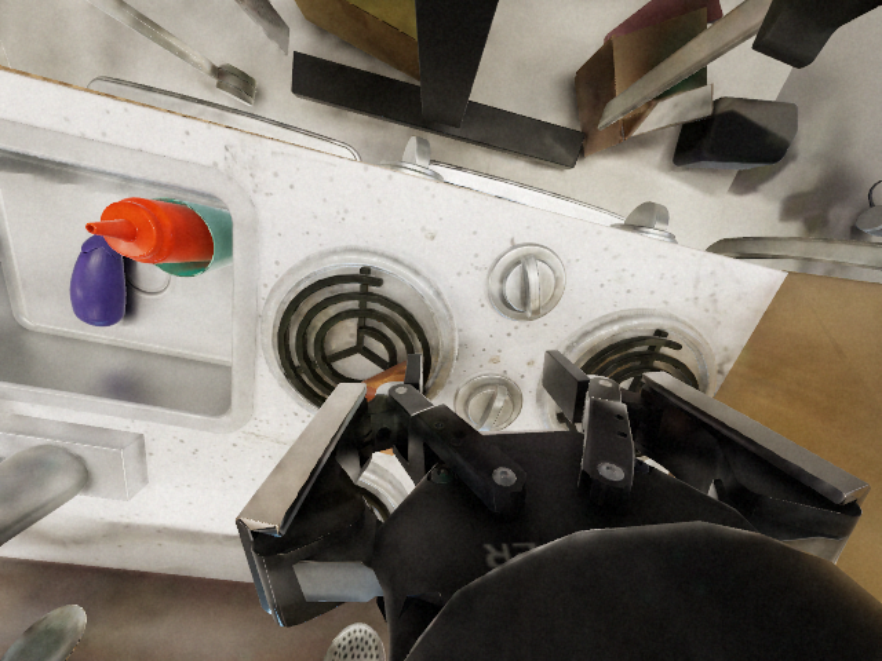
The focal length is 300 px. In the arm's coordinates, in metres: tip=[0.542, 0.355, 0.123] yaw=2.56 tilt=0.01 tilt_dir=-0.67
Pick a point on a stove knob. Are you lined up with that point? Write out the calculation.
Stove knob: pixel (527, 289)
Where the gripper would land: (469, 330)
Offset right in the picture ~ 0.033 m
Offset up in the picture ~ 0.033 m
Picture right, in the arm's axes = (cos(yaw), sin(yaw)) = (cos(2.56), sin(2.56)) = (-0.836, 0.549)
Picture up, in the arm's axes = (-sin(yaw), cos(yaw)) = (-0.549, -0.836)
Move = offset right * picture right + offset up * picture up = 0.033 * (-0.836, 0.549) + 0.033 * (-0.549, -0.836) = (-0.046, -0.009) m
New position = tip + move = (0.542, 0.355) + (-0.046, -0.009) = (0.496, 0.346) m
Length of the move = sqrt((-0.046)**2 + (-0.009)**2) = 0.047 m
Lined up (within 0.02 m)? 0.047 >= 0.02, so no
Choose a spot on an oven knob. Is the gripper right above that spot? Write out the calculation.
Oven knob: pixel (421, 157)
Where the gripper would land: (469, 330)
Offset right in the picture ~ -0.033 m
Offset up in the picture ~ 0.115 m
Picture right, in the arm's axes = (cos(yaw), sin(yaw)) = (cos(2.56), sin(2.56)) = (-0.836, 0.549)
Picture up, in the arm's axes = (-sin(yaw), cos(yaw)) = (-0.549, -0.836)
Move = offset right * picture right + offset up * picture up = -0.033 * (-0.836, 0.549) + 0.115 * (-0.549, -0.836) = (-0.036, -0.114) m
New position = tip + move = (0.542, 0.355) + (-0.036, -0.114) = (0.506, 0.241) m
Length of the move = sqrt((-0.036)**2 + (-0.114)**2) = 0.120 m
Lined up (within 0.02 m)? 0.120 >= 0.02, so no
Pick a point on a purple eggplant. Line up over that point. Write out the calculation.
Purple eggplant: pixel (98, 298)
Where the gripper would land: (469, 330)
Offset right in the picture ~ -0.290 m
Offset up in the picture ~ 0.019 m
Picture right, in the arm's axes = (cos(yaw), sin(yaw)) = (cos(2.56), sin(2.56)) = (-0.836, 0.549)
Picture up, in the arm's axes = (-sin(yaw), cos(yaw)) = (-0.549, -0.836)
Move = offset right * picture right + offset up * picture up = -0.290 * (-0.836, 0.549) + 0.019 * (-0.549, -0.836) = (0.232, -0.175) m
New position = tip + move = (0.542, 0.355) + (0.232, -0.175) = (0.774, 0.180) m
Length of the move = sqrt(0.232**2 + (-0.175)**2) = 0.291 m
Already lined up (within 0.02 m)? 0.291 >= 0.02, so no
